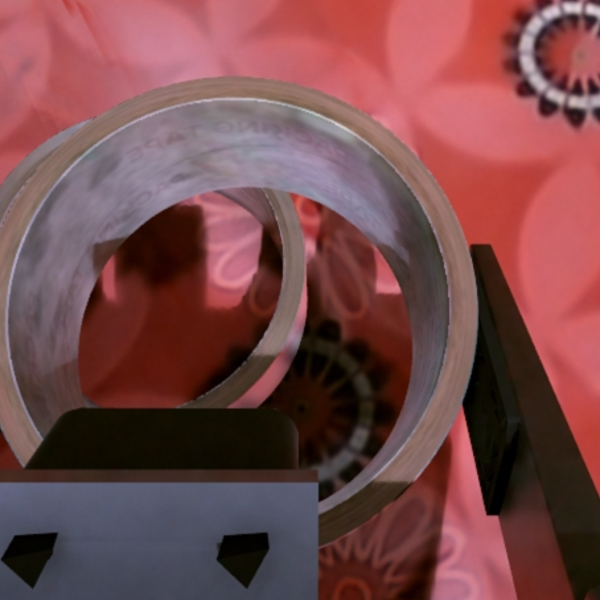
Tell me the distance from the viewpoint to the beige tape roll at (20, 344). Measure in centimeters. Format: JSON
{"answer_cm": 14.5}

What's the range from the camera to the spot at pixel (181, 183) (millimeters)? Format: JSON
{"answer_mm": 183}

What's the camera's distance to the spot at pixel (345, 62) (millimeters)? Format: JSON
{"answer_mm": 271}

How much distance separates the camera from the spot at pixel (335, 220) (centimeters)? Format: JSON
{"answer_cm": 26.0}

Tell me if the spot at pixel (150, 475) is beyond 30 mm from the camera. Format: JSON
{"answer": true}

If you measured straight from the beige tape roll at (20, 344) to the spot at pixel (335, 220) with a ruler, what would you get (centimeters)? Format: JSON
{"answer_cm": 13.5}

